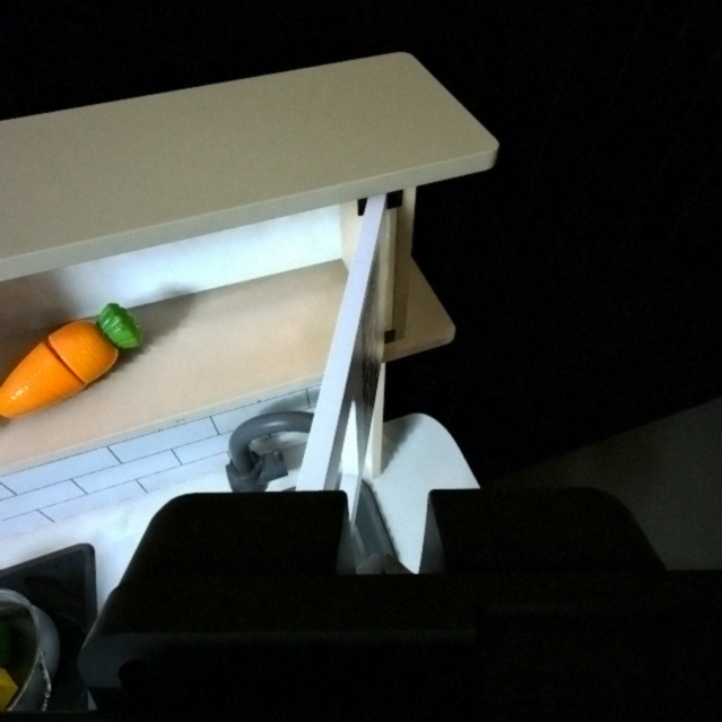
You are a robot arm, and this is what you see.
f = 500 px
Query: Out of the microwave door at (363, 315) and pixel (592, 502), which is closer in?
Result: pixel (592, 502)
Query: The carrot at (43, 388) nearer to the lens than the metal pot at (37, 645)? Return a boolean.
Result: true
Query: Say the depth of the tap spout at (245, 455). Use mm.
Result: about 501 mm
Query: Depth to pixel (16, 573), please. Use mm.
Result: about 510 mm
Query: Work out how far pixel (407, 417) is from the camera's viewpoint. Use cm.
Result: about 61.7 cm
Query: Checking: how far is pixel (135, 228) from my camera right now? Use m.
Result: about 0.214 m
